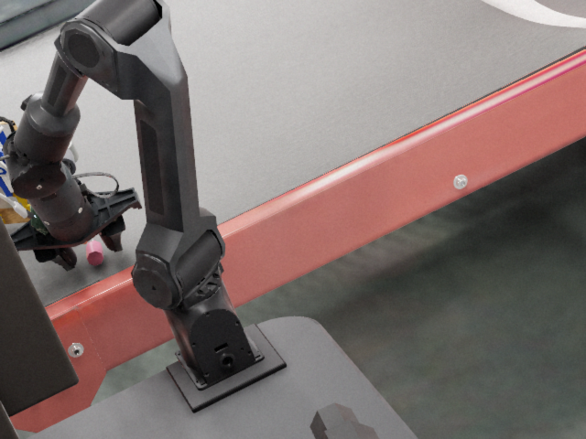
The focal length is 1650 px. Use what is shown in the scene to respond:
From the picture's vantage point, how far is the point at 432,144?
2013 millimetres

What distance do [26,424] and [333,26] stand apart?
0.785 metres

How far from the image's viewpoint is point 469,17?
2271mm

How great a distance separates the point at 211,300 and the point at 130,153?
0.550 m

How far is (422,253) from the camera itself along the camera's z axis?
334.6 cm

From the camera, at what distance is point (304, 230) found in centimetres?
199.7

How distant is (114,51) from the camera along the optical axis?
5.120ft

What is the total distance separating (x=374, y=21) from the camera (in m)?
2.370

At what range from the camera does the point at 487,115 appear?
2025 millimetres

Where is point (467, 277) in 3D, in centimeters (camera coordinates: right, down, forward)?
(33.9, 11.3, 321.4)

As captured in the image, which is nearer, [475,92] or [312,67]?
[475,92]

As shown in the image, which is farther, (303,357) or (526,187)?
(526,187)

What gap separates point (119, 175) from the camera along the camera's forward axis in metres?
2.205

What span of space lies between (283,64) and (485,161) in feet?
1.369

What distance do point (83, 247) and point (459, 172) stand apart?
474 mm

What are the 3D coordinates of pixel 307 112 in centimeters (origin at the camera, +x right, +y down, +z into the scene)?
(1.9, -14.2, 218.1)

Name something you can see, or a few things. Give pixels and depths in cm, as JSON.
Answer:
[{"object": "peg", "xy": [96, 252], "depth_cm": 199.2}]

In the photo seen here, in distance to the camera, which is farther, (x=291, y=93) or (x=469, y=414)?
(x=469, y=414)
